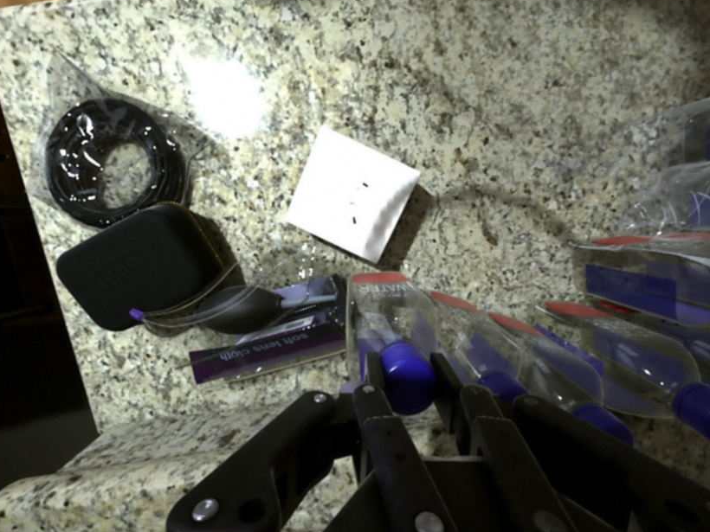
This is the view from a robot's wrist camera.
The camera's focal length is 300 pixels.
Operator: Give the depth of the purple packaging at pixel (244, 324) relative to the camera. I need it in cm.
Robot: 27.8 centimeters.
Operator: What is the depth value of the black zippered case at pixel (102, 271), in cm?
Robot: 29.5 centimeters.
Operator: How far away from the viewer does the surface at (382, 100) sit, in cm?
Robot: 32.1 centimeters.
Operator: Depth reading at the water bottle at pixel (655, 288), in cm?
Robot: 23.7 centimeters.
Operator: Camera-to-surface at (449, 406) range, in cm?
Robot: 12.7 centimeters.
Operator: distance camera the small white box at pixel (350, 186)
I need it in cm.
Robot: 29.0 centimeters.
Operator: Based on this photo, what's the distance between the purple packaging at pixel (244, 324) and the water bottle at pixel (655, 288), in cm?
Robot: 35.2 centimeters.
